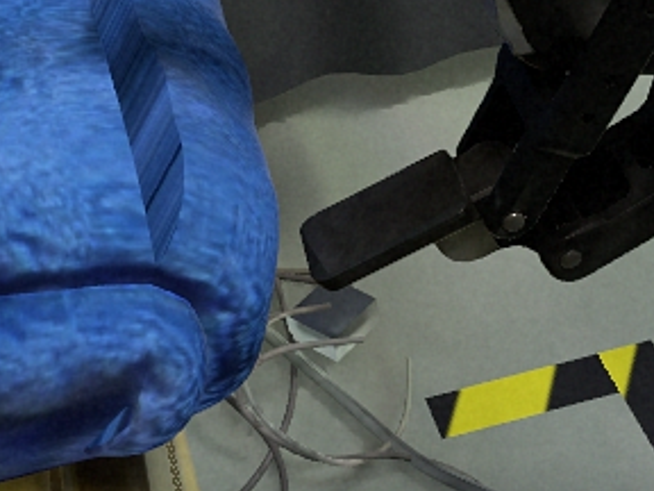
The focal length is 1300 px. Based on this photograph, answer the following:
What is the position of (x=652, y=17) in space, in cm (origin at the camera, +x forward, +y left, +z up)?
(24.9, -6.1, 4.3)

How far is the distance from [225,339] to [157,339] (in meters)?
0.019

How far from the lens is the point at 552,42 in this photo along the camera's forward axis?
0.843 feet

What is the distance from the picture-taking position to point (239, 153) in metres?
0.243

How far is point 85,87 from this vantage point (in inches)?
9.25

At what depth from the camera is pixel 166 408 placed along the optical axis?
0.748ft

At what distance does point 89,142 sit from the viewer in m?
0.224

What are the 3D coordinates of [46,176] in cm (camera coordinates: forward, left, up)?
(21.8, 4.7, 1.2)

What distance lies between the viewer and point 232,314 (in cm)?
23.4

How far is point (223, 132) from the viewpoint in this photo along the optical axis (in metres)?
0.245

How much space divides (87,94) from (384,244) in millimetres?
80

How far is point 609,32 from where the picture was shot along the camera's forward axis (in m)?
0.251

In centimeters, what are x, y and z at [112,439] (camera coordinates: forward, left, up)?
(23.2, 3.8, -3.4)

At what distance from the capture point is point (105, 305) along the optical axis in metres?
0.219
